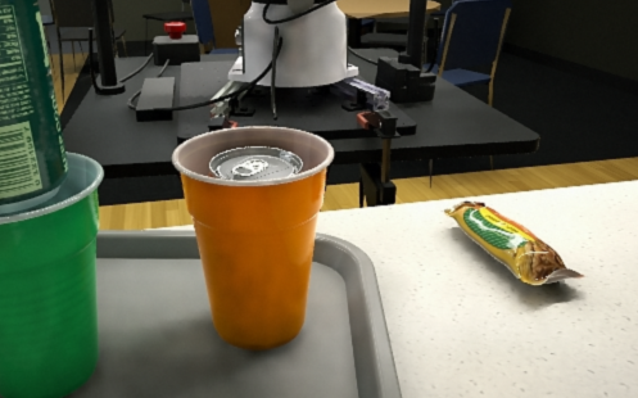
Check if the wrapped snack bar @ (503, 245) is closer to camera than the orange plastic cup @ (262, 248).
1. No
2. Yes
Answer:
1
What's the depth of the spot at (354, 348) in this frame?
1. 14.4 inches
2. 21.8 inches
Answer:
1
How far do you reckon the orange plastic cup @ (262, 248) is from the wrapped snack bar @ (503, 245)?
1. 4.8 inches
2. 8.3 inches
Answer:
2
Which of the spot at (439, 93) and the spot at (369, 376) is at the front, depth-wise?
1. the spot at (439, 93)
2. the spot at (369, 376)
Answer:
2
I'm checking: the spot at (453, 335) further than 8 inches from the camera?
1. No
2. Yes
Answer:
2
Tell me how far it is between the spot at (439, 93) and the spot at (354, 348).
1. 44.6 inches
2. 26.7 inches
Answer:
2
